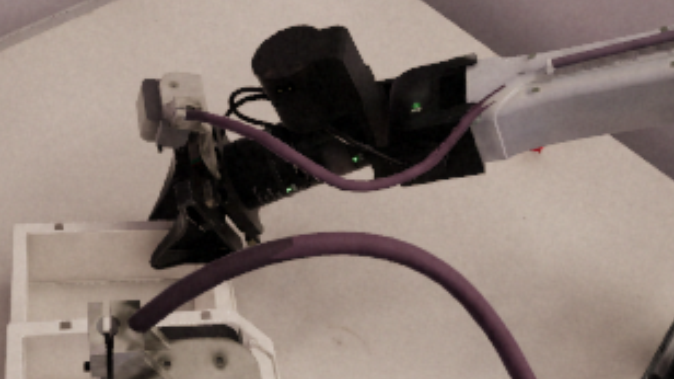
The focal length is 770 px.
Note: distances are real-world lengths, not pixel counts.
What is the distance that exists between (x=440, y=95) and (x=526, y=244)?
356mm

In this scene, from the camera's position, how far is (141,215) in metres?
0.730

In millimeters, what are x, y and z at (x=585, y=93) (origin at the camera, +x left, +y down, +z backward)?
(-161, -63, -511)

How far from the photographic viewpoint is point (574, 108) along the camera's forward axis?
521mm

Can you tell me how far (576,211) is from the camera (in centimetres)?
90.9

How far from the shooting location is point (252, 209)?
0.602 m

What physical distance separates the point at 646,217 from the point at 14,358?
73.8 cm

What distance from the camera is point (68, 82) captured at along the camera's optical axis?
2.636ft

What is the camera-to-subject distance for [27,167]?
724 mm

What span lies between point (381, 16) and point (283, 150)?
2.050 feet

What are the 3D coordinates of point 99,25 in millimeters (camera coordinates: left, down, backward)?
(275, -190, -869)

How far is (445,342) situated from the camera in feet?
2.447

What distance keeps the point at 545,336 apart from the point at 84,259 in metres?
0.450

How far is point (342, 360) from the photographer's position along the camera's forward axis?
701mm

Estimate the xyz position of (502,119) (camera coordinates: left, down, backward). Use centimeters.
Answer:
(-11.1, -4.8, -52.8)

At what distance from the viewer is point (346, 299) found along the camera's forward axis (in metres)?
0.742
